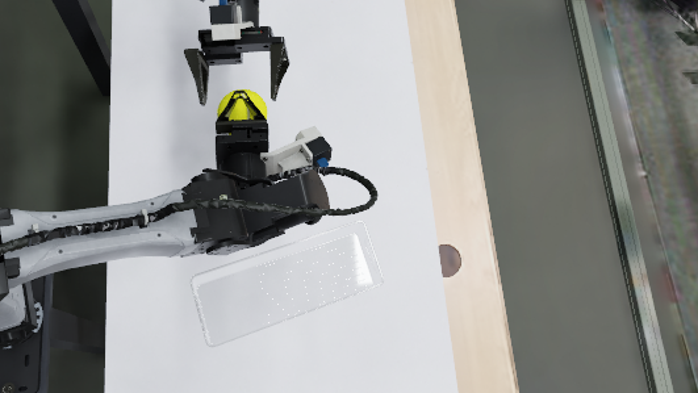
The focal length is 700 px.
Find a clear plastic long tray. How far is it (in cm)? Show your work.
Location: (251, 287)
Opposite edges: (198, 315), (377, 256)
Apparent size = √((377 − 198)² + (315 − 256)²) = 188 px
True size ≈ 27.4 cm
Depth = focal length × true size / apparent size = 700 × 27.4 / 188 = 102.0 cm
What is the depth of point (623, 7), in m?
2.28
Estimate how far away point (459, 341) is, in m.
1.12
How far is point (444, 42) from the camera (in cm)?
131.2
